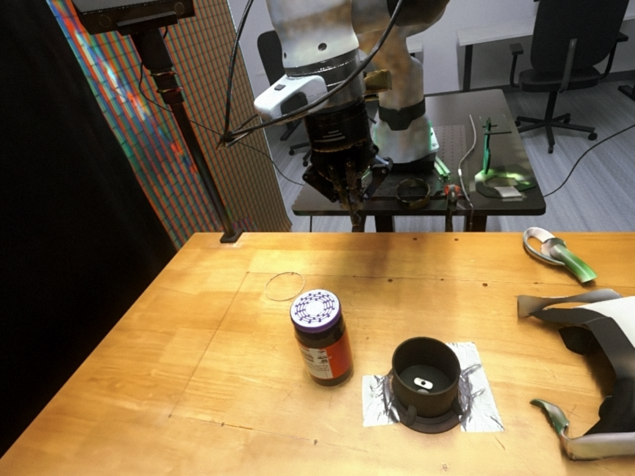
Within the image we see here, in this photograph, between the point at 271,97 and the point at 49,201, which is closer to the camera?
the point at 271,97

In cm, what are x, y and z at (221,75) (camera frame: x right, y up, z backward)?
(-40.2, 67.7, -144.4)

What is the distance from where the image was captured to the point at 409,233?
741 mm

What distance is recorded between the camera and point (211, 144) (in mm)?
1385

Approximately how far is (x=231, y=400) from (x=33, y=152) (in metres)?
0.589

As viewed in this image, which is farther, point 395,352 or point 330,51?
point 395,352

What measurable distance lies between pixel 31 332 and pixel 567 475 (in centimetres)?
80.5

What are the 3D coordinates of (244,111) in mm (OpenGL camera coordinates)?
(-345, 592, -1624)

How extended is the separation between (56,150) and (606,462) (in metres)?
0.995

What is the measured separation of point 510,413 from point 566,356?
12.1cm

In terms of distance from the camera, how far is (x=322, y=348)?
0.435 m

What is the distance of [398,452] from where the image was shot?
41.0cm

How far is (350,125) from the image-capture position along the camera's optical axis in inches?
15.90

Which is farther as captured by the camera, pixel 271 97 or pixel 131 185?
pixel 131 185

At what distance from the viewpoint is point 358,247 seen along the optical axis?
73.4 centimetres

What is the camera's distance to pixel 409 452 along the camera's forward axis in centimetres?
40.8

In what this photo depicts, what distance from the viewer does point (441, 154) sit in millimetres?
1017
